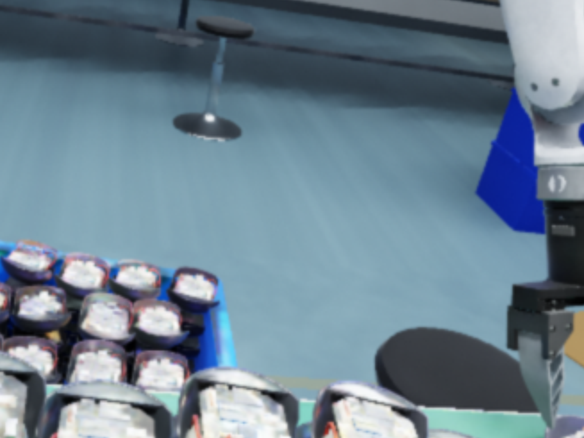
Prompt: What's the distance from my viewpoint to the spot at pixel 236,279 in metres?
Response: 2.28 meters

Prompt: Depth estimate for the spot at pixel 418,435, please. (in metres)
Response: 0.41 meters

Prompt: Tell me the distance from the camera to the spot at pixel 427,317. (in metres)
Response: 2.35 meters

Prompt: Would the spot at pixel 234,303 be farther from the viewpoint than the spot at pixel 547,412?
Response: yep

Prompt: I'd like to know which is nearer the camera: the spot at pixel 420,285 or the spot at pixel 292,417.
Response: the spot at pixel 292,417

